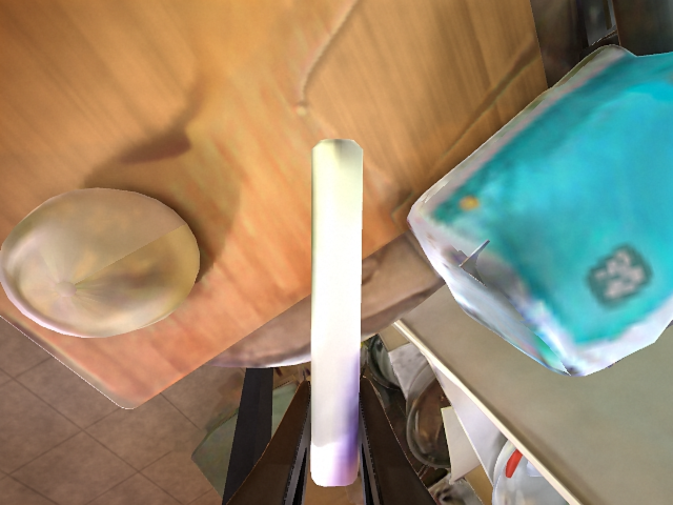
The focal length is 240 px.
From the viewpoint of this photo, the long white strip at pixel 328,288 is 67 millimeters away.
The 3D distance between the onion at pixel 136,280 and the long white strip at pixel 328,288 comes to 79 millimeters.
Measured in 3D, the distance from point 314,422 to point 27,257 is 112 millimeters.
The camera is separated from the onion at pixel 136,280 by 93 millimeters.
